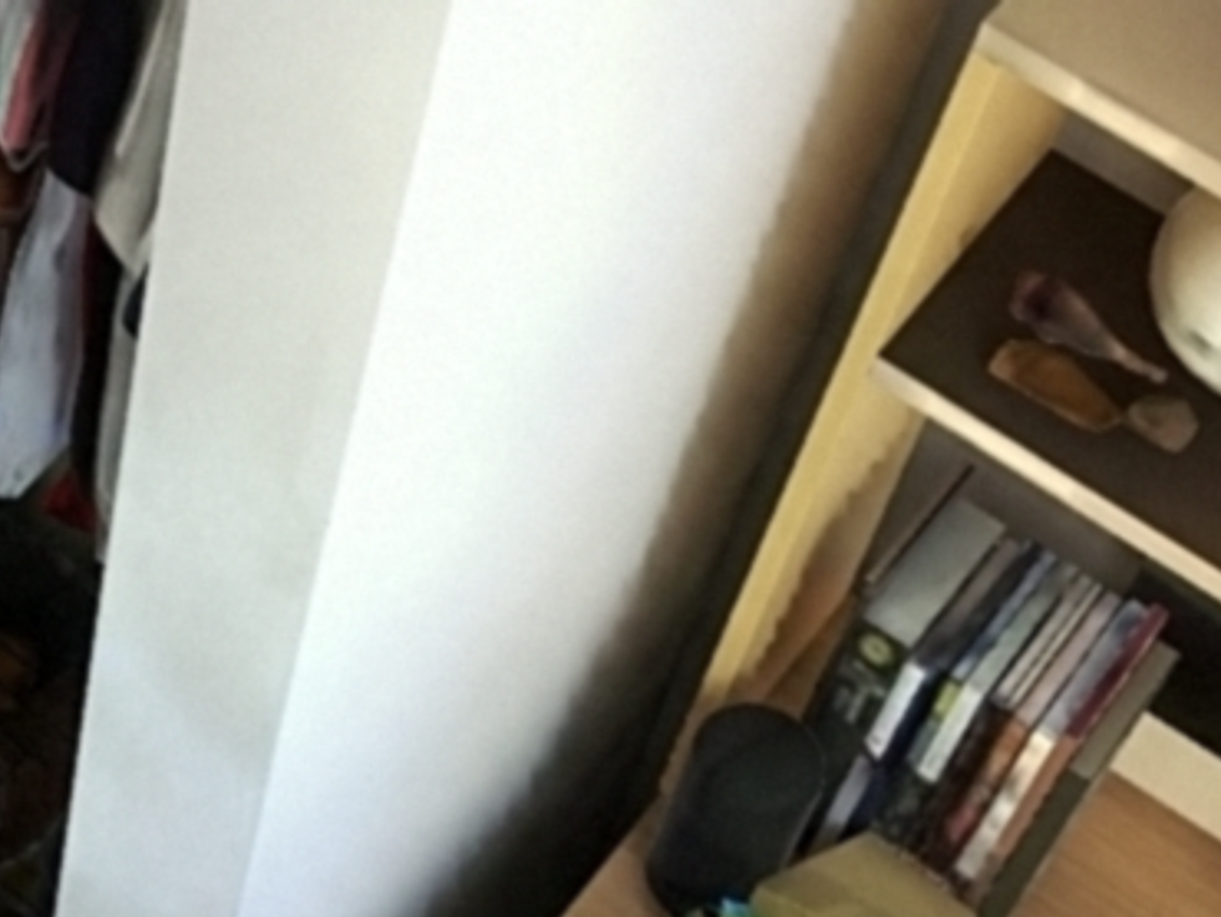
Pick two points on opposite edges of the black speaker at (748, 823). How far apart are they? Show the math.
Physical size ≈ 9.6 cm
Endpoints: (673, 786), (794, 847)
Apparent size = √((794 - 673)² + (847 - 786)²) = 136 px
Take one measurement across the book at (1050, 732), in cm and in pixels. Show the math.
Physical size ≈ 25.0 cm
Endpoints: (947, 892), (1135, 601)
Apparent size = √((1135 - 947)² + (892 - 601)²) = 346 px
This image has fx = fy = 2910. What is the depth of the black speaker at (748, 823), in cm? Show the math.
Depth = focal length · physical size / apparent size = 2910 · 9.6 / 136 = 205.4 cm
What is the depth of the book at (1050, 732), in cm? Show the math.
Depth = focal length · physical size / apparent size = 2910 · 25.0 / 346 = 210.3 cm
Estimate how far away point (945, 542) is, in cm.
203.3
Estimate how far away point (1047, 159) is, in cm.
194.6
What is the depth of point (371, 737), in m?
1.75
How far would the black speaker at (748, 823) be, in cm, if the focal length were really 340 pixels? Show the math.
Depth = focal length · physical size / apparent size = 340 · 9.6 / 136 = 24.0 cm
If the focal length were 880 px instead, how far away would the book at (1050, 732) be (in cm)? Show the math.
Depth = focal length · physical size / apparent size = 880 · 25.0 / 346 = 63.6 cm
